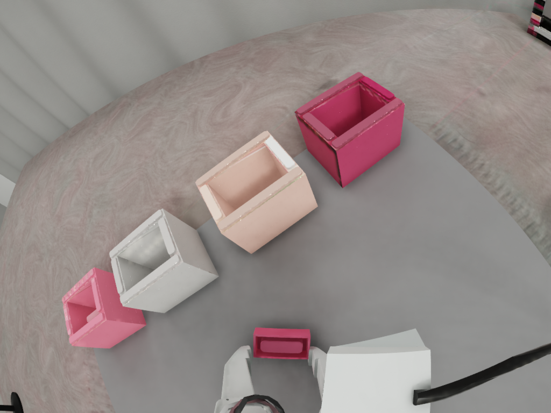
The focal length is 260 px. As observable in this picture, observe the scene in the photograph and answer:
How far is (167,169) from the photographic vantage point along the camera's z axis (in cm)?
27.1

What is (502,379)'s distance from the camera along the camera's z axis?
3.91 inches

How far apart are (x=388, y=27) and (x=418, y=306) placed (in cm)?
33.9

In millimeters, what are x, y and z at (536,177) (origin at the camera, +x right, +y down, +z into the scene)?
(225, -25, 145)

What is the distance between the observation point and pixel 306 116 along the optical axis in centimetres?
17.0

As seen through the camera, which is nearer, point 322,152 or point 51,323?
point 322,152

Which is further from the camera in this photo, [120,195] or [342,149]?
[120,195]

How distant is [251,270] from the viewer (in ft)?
0.621

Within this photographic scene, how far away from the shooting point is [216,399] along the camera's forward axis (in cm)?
15.3

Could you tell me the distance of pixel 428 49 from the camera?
0.780 feet

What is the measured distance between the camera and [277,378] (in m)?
0.150

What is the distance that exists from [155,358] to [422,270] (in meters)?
0.218

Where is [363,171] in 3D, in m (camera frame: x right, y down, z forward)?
(0.068, -0.027, 0.193)

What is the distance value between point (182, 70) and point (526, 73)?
494mm

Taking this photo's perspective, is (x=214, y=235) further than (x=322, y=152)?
Yes

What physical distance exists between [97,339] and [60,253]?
0.654 ft

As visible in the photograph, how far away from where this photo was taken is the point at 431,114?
202mm
